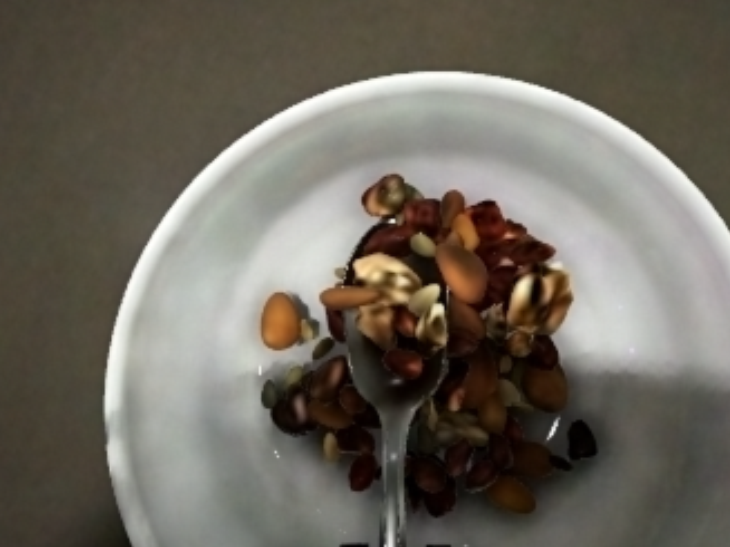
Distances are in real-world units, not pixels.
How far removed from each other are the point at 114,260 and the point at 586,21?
0.229 meters

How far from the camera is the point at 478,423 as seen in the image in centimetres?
14.3

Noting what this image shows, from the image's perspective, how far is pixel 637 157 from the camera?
0.101 metres

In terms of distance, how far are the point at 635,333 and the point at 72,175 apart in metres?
0.232

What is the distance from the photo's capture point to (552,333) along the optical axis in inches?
5.74

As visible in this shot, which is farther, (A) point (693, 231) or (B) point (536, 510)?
(B) point (536, 510)

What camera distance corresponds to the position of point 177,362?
0.126 m

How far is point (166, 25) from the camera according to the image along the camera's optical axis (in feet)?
0.636

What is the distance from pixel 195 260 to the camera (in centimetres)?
12.2

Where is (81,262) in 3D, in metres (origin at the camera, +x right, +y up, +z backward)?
(-0.119, 0.005, -0.189)

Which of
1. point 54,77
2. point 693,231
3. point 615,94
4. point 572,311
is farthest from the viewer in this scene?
point 54,77

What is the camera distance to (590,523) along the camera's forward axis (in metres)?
0.125

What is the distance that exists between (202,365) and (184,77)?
13.1 cm

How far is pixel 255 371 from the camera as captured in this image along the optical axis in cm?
15.2

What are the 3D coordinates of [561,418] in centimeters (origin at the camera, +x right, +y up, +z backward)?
(7.1, -5.2, -14.4)

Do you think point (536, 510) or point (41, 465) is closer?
point (536, 510)

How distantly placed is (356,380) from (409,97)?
8.9 cm
